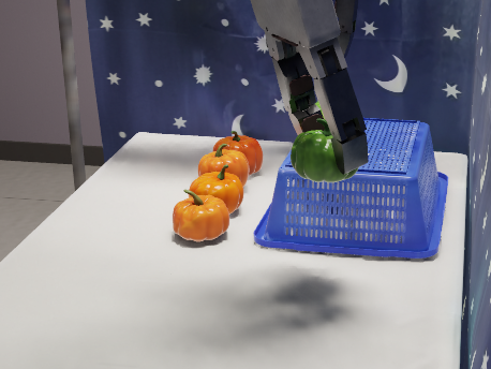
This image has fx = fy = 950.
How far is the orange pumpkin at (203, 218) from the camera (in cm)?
131.0
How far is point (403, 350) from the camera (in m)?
1.086
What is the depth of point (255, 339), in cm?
109.9
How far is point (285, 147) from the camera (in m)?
1.745
